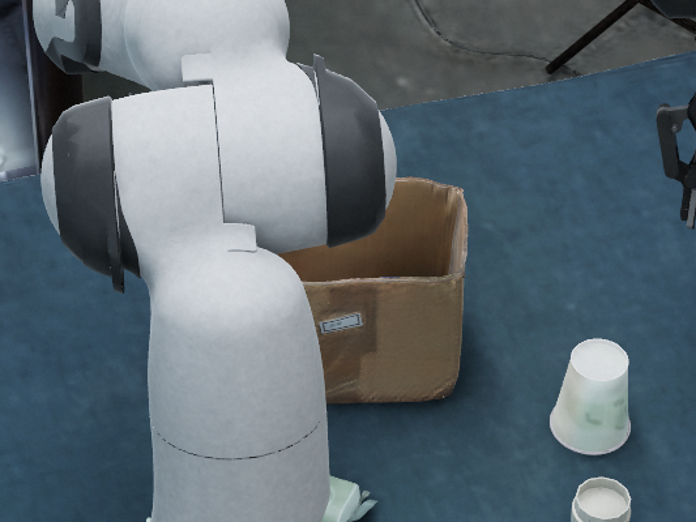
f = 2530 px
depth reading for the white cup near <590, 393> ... 2.24 metres
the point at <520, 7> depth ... 3.94 metres
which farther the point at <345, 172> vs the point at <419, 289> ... the point at <419, 289>
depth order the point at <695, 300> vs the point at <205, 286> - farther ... the point at <695, 300>
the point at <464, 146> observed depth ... 2.57 metres
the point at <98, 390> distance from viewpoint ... 2.32 metres
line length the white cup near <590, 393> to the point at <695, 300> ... 0.23 metres
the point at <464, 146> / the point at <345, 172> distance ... 1.04 metres
